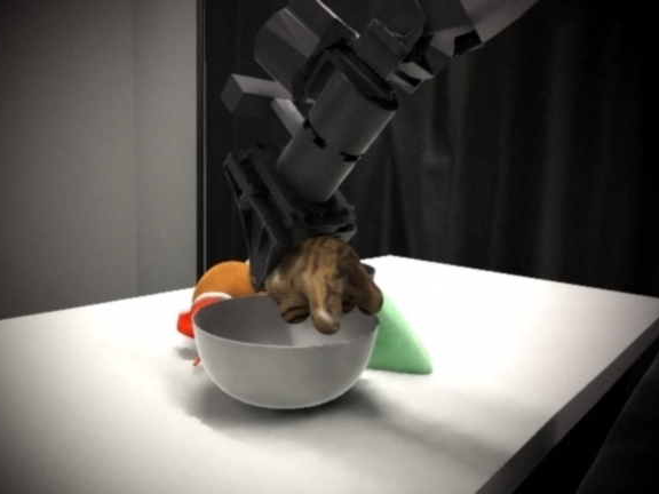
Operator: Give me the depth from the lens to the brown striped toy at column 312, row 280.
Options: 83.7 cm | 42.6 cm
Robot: 42.6 cm
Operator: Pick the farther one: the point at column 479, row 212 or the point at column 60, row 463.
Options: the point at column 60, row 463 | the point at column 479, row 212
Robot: the point at column 479, row 212
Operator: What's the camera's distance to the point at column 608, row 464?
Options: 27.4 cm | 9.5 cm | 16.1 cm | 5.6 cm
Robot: 27.4 cm
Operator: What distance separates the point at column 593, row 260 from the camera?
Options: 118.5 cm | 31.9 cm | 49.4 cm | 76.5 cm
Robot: 118.5 cm
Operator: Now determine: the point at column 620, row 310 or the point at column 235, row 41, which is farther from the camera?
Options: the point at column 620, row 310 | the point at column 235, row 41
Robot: the point at column 235, row 41
